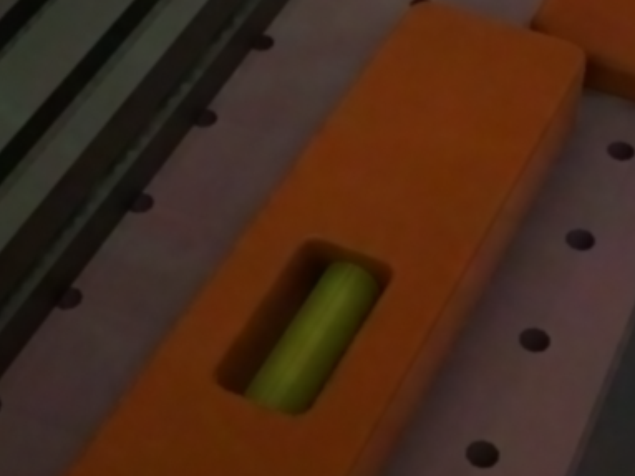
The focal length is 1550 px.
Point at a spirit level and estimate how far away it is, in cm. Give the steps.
Pixel: (219, 405)
Edge pixels: (214, 272), (411, 417)
Size in pixels = √((411 − 214)² + (417 − 272)²) = 245 px
Real size ≈ 3.9 cm
Depth = focal length × real size ÷ size in pixels = 1550 × 3.9 ÷ 245 = 24.7 cm
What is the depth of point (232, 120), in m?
0.302
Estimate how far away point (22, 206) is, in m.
0.250
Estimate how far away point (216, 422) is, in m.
0.227
